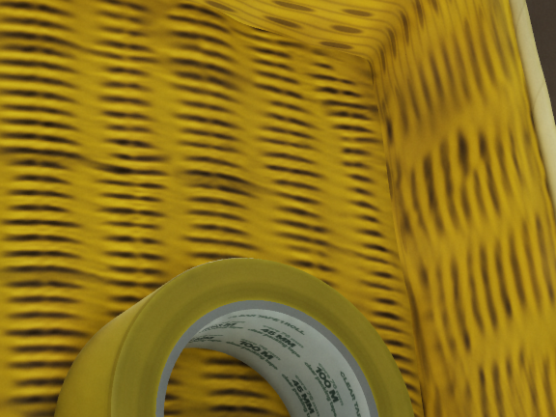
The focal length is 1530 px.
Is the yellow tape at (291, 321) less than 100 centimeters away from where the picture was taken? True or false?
true
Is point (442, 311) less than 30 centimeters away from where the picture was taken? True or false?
false
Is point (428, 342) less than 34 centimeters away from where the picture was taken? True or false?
false
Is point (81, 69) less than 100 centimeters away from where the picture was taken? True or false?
true
